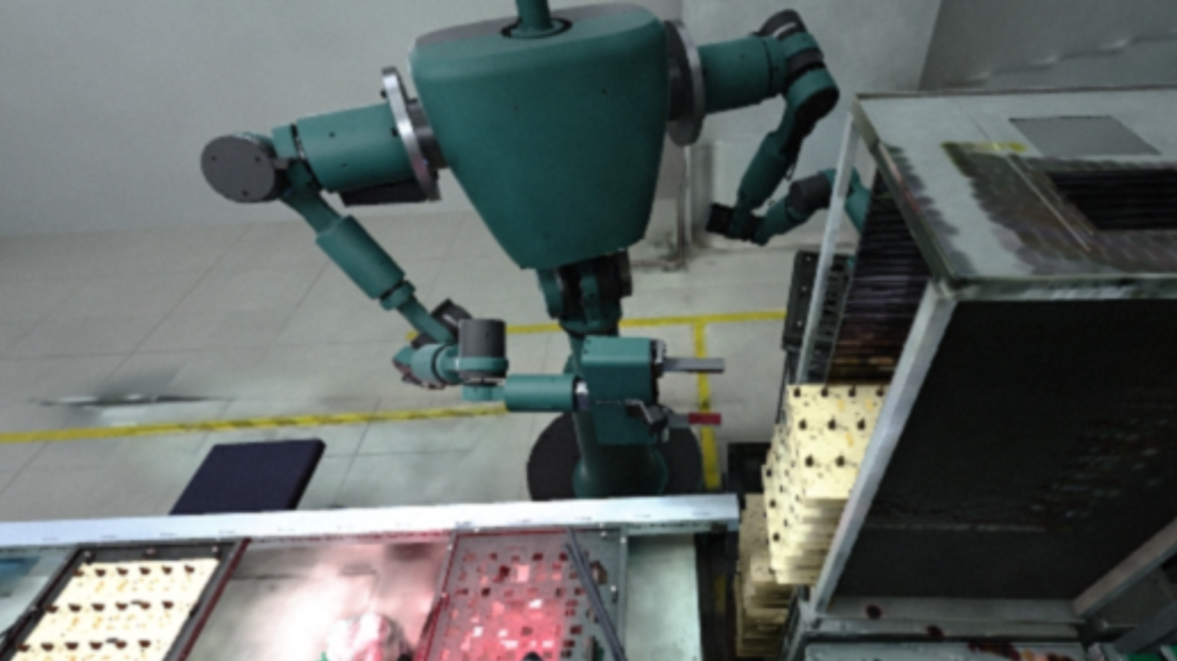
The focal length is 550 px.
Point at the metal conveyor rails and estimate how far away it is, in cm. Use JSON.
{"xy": [690, 507], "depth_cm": 84.9}
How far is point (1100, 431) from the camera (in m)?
0.48
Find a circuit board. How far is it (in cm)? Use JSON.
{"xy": [76, 618], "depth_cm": 77.0}
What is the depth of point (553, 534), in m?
0.83
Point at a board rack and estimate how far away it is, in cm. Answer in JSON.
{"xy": [1162, 374], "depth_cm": 42.8}
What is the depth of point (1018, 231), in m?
0.39
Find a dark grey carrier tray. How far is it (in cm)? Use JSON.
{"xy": [541, 539], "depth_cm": 82.5}
